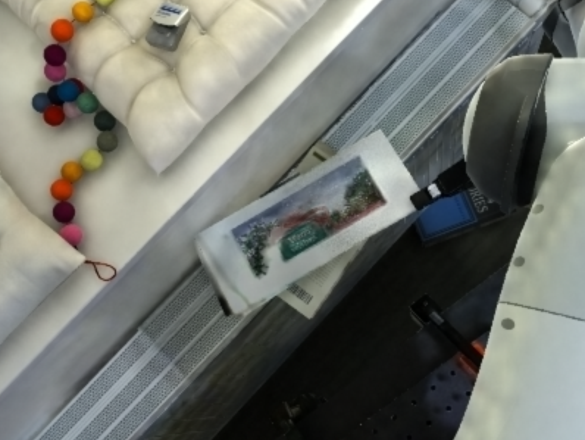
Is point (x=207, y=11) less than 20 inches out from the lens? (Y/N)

N.

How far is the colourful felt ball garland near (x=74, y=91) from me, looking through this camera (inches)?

Roughly 34.5 inches.

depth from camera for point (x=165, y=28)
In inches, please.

Roughly 32.6 inches.

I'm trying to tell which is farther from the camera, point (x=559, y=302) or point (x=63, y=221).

Point (x=63, y=221).

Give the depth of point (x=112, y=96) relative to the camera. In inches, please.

Roughly 33.3 inches.

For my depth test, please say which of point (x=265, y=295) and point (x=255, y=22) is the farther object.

Point (x=265, y=295).

